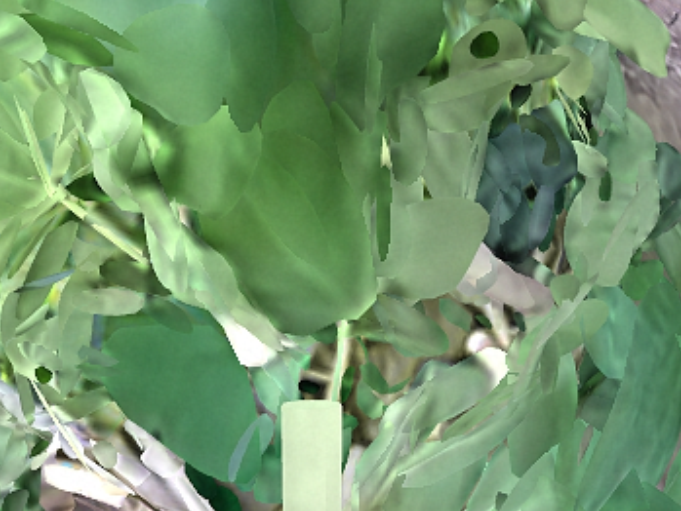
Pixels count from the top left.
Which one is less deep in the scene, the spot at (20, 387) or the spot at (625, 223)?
The spot at (20, 387).
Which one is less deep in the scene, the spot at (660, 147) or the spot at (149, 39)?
The spot at (149, 39).
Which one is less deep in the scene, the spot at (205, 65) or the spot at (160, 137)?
The spot at (205, 65).
